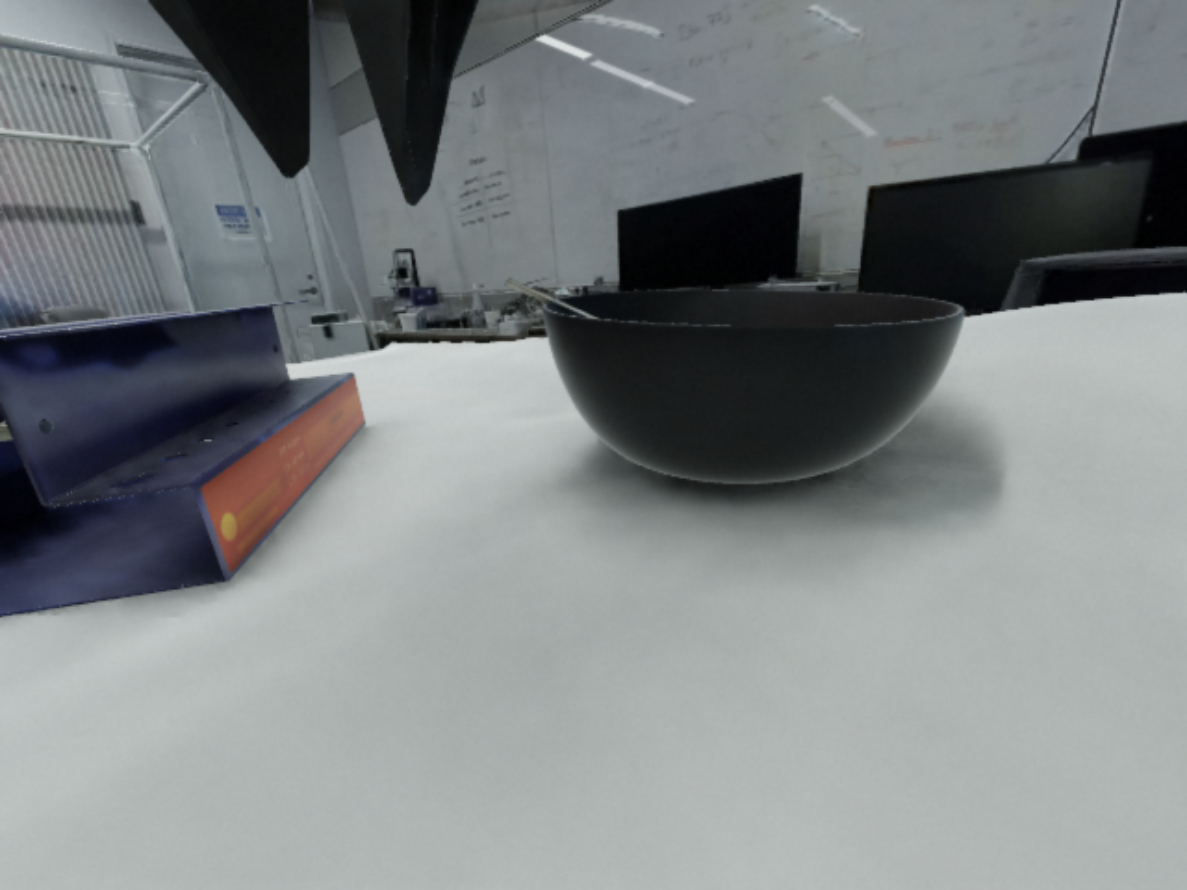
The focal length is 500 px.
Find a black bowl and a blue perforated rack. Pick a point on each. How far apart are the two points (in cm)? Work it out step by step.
Black bowl: at (727, 379), depth ~ 15.5 cm
Blue perforated rack: at (86, 416), depth ~ 16.1 cm
Offset across the image ~ 20.3 cm
Depth offset = 16.1 - 15.5 = 0.6 cm
Total distance = sqrt(offset across the image**2 + depth offset**2) = sqrt(20.3**2 + 0.6**2) = 20.3 cm
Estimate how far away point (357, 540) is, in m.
0.183
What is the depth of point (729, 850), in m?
0.078
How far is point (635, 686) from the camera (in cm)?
11.0
